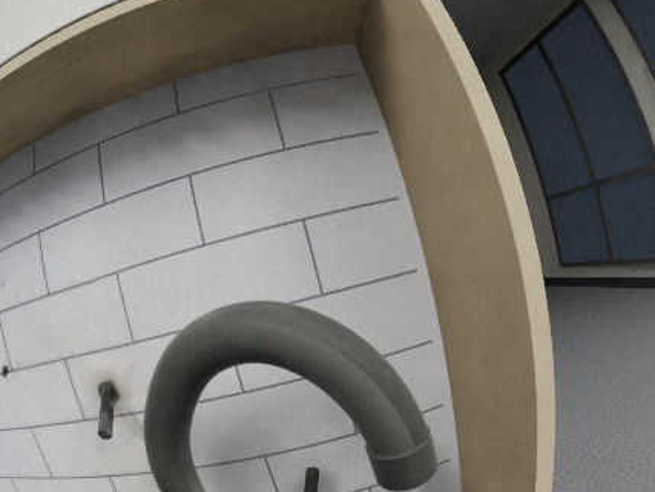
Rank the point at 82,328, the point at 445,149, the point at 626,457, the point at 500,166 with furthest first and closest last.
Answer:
the point at 626,457
the point at 82,328
the point at 445,149
the point at 500,166

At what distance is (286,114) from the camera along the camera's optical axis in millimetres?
170

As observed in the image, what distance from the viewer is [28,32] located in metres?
0.097

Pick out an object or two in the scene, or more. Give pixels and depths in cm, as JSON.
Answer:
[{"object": "cupboard door", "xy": [57, 0], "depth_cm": 10.0}]

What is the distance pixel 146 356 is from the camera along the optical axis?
0.150 metres

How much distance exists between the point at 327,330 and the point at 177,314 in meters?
0.094

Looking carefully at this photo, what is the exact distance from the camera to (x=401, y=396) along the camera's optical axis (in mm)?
92

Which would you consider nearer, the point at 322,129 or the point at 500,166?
the point at 500,166

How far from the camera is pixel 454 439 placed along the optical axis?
163 millimetres

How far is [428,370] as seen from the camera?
16.5cm

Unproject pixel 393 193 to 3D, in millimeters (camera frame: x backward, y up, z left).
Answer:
(-172, 27, -33)

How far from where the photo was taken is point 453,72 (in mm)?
102

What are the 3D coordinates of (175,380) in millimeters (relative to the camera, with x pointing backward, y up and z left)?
(-102, -45, 52)

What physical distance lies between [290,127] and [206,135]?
43mm

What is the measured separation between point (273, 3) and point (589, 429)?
4.825 feet

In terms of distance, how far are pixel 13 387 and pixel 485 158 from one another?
27.1 centimetres

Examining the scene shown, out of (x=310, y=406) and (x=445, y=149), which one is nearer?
(x=445, y=149)

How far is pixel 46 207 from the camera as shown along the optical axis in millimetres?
150
